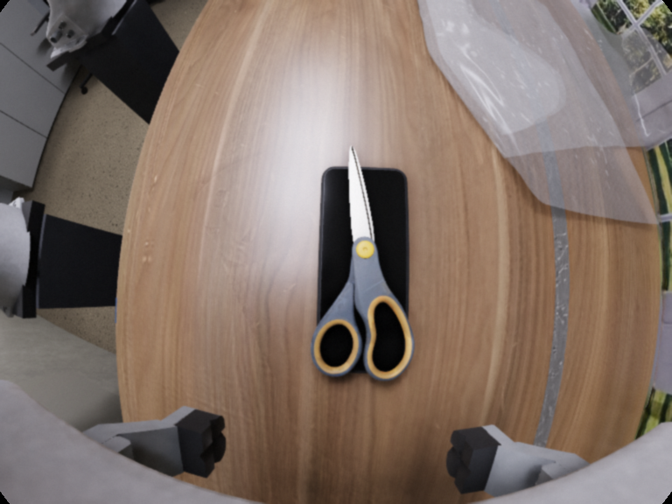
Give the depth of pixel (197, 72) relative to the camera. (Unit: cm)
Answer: About 27.3 cm.
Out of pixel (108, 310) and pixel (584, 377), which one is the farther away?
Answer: Pixel (108, 310).
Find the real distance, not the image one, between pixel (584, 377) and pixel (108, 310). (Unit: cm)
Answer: About 169.4 cm.
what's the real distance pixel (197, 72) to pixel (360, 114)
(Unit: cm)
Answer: About 21.4 cm.
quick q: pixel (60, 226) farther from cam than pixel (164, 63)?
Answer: No.
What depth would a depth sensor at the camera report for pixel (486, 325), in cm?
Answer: About 23.0 cm.
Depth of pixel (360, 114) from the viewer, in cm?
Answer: About 25.7 cm.
